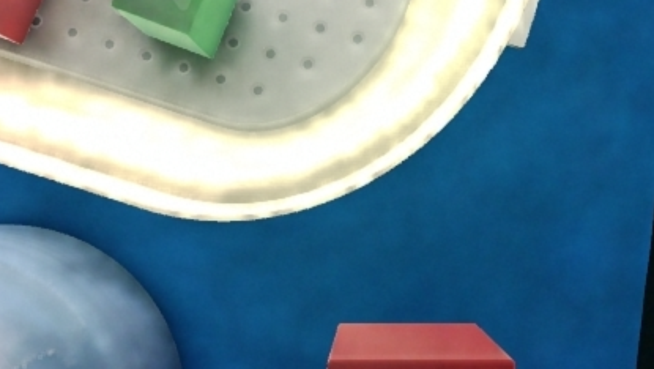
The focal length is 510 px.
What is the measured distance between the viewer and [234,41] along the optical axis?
0.210 meters

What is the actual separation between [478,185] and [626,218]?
0.201 feet

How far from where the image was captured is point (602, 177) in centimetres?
19.9

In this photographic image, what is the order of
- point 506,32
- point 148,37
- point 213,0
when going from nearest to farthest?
point 506,32 → point 213,0 → point 148,37

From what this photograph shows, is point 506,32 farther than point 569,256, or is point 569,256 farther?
point 569,256

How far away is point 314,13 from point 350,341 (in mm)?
151

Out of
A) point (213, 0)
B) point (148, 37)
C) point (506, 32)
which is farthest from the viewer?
point (148, 37)

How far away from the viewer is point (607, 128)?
200mm

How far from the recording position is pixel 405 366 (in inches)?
3.09

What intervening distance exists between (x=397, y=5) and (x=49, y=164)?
0.450 feet

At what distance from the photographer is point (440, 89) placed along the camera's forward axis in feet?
0.538

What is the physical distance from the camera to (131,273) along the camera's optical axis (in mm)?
213

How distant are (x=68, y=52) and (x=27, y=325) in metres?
0.108

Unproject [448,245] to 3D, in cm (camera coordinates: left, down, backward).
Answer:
(-4.9, 2.4, -20.3)

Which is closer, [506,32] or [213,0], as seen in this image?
[506,32]

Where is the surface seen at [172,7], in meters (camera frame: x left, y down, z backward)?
(0.053, -0.061, -0.181)

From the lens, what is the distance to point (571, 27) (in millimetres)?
204

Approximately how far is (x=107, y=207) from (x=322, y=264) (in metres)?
0.090

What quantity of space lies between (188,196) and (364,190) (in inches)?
2.80

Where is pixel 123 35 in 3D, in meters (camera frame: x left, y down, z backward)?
(0.081, -0.060, -0.213)

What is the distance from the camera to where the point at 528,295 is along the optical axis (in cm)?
19.9

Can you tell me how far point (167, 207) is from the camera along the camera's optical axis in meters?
0.159

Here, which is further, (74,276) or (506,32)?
(74,276)
